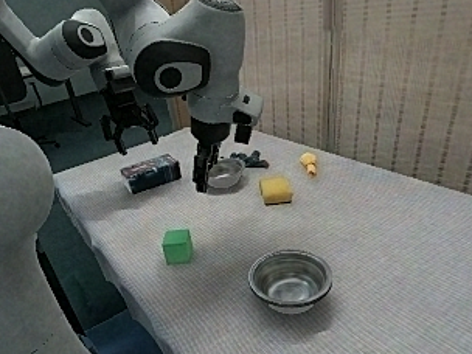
Hey, how wide's the steel bowl near (297, 284) (cm)?
13.1
